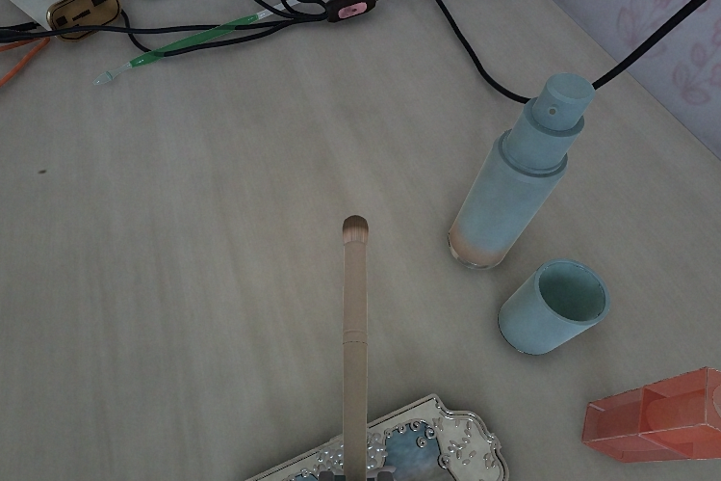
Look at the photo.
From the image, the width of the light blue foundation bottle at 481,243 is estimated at 3.2 cm.
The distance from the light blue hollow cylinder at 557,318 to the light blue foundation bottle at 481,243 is 5.6 cm.
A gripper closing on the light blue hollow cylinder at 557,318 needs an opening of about 3.4 cm.
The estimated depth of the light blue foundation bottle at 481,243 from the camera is 21.7 cm.
